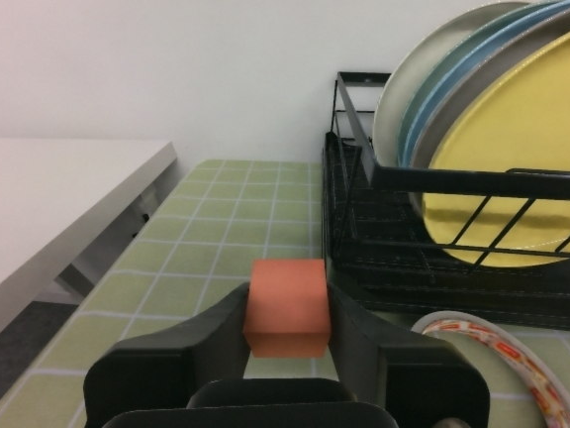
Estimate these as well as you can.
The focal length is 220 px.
**Which of pixel (516, 80) and the black dish rack at pixel (392, 274) is the camera farther from?
A: the black dish rack at pixel (392, 274)
B: pixel (516, 80)**
A

**Which of pixel (19, 325) and pixel (392, 251) is the camera farther from?
A: pixel (19, 325)
B: pixel (392, 251)**
A

**Which of pixel (67, 401) and pixel (299, 284) is the camera farther from?
A: pixel (67, 401)
B: pixel (299, 284)**
A

**Which of pixel (153, 154) and pixel (397, 313) is the camera farther from?
A: pixel (397, 313)
B: pixel (153, 154)**
B

